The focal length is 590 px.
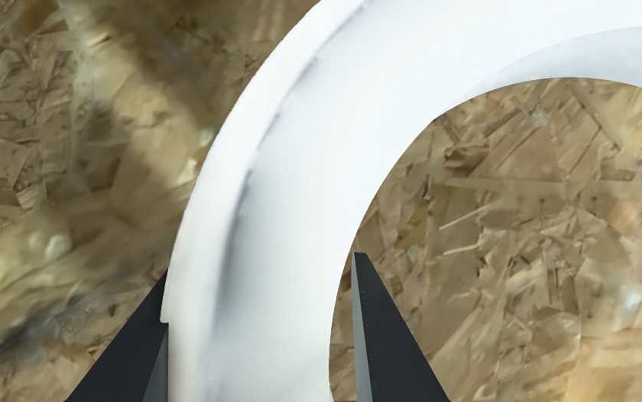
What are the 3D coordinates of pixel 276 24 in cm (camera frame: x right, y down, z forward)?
(-1.5, -5.9, 19.8)

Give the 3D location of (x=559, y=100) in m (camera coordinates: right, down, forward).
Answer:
(0.080, -0.034, 0.200)

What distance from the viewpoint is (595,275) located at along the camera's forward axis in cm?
19.8

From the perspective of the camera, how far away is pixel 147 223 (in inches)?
7.64

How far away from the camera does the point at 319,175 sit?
0.217 feet

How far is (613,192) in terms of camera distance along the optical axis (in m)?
0.20

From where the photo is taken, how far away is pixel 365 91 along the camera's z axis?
6.7 centimetres

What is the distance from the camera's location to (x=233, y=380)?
65 mm

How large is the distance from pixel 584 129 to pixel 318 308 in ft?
0.54

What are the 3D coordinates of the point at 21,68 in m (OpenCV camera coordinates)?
(-0.101, -0.045, 0.195)

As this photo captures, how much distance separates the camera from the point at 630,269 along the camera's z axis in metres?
0.20

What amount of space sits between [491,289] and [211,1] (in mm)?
134

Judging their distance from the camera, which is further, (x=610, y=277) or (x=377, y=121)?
(x=610, y=277)

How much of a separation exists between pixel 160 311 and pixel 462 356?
0.491ft

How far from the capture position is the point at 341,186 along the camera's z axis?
0.07 metres

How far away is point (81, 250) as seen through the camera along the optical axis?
7.61 inches

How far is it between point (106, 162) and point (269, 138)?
0.473 feet

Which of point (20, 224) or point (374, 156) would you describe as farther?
point (20, 224)

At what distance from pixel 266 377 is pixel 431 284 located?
13.8 centimetres

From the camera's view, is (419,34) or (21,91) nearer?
(419,34)

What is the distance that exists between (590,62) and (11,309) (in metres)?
0.18
